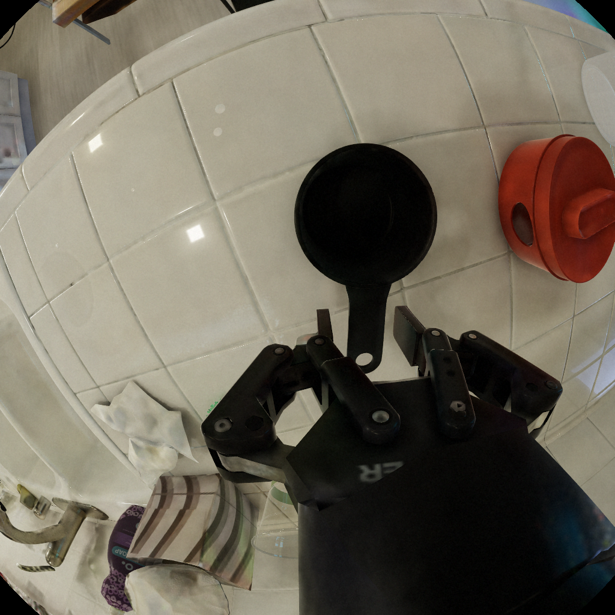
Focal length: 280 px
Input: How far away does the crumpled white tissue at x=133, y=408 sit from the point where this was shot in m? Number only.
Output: 0.24
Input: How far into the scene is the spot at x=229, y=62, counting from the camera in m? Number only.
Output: 0.14
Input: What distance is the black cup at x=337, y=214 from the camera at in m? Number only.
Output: 0.19
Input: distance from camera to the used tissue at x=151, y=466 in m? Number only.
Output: 0.27
